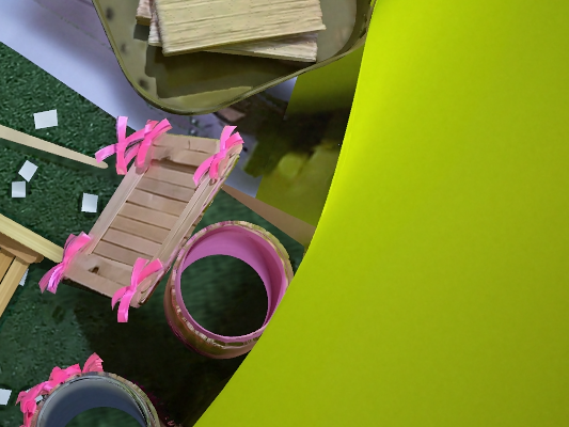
Would you say the spot at [538, 199] or the pink bow at [122, 123] is farther from the camera?
1) the spot at [538, 199]
2) the pink bow at [122, 123]
Answer: 2)
Find the distance between the wooden stick cup at [64, 401] and the camera.
1) 98 cm
2) 194 cm
3) 386 cm
Answer: 1)
Would you say the pink lined stick cup at [246, 235] sits under 60 cm away from the camera?
1) Yes
2) No
Answer: 2)
Compare the depth of the spot at [242, 267] and the spot at [472, 223]. Which is farther?
1) the spot at [242, 267]
2) the spot at [472, 223]
Answer: 1)
